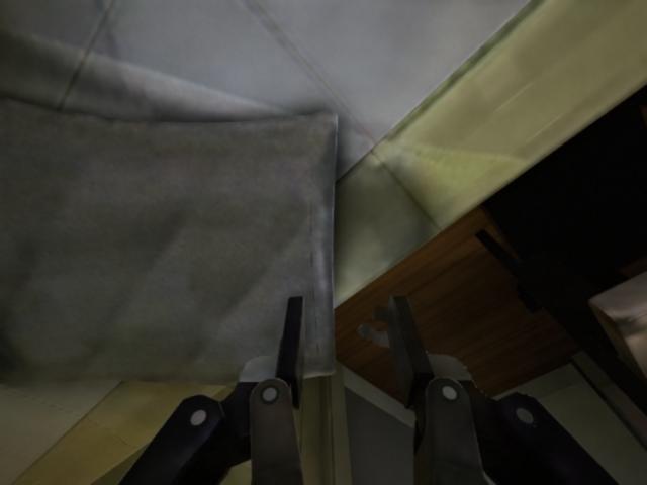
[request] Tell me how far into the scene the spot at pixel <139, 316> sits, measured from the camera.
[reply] approximately 174 millimetres
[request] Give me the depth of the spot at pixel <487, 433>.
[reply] approximately 80 millimetres
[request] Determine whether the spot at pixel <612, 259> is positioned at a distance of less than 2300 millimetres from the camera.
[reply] yes
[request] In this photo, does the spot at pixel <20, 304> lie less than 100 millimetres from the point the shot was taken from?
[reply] no
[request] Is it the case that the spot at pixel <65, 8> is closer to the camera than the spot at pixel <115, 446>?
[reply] yes
